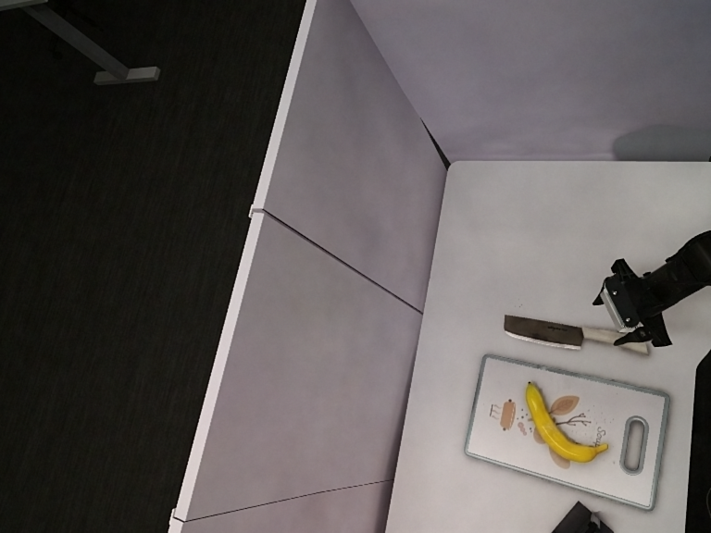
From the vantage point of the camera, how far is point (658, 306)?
0.819 metres

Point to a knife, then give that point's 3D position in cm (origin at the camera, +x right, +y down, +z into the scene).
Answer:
(561,334), at (44.2, 14.6, 116.2)

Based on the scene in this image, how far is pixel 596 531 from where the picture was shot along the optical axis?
942mm

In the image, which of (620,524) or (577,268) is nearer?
(620,524)

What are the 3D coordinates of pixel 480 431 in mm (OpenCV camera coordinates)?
(269, 358, 1170)

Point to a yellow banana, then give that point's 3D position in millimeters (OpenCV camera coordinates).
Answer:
[575, 451], at (430, 361, 1057)

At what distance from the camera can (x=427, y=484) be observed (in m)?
1.195

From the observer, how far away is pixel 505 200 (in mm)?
1299

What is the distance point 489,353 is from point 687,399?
0.386 m

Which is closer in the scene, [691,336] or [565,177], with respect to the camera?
[691,336]

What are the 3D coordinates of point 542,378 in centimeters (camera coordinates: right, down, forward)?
(39.6, 23.7, 114.9)

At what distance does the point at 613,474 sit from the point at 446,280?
0.528 m

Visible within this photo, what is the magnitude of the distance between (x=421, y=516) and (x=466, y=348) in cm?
38.0

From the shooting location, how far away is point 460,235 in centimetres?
132.0

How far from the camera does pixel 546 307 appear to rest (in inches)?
47.02

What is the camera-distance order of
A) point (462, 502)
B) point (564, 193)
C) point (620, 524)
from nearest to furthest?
1. point (620, 524)
2. point (462, 502)
3. point (564, 193)

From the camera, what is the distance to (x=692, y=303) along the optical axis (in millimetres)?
1084

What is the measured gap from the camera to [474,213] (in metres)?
1.321

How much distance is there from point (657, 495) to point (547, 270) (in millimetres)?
486
